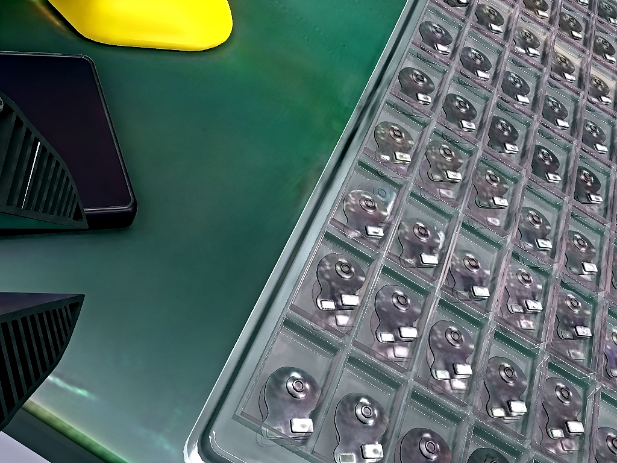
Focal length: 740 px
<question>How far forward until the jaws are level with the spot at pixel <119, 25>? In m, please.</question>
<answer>0.126 m</answer>
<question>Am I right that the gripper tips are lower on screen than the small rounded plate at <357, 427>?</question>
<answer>no</answer>
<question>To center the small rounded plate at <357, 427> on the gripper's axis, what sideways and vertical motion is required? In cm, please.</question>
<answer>7.1 cm right and 5.9 cm down</answer>
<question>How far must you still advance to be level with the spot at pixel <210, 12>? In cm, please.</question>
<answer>15.7 cm</answer>
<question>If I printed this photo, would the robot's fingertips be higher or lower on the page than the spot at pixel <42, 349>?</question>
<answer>higher</answer>
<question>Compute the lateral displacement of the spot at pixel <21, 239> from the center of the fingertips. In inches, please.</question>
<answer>1.6 in left</answer>
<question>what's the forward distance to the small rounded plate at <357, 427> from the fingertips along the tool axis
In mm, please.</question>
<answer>92 mm</answer>
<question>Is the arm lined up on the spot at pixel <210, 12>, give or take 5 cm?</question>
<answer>no</answer>
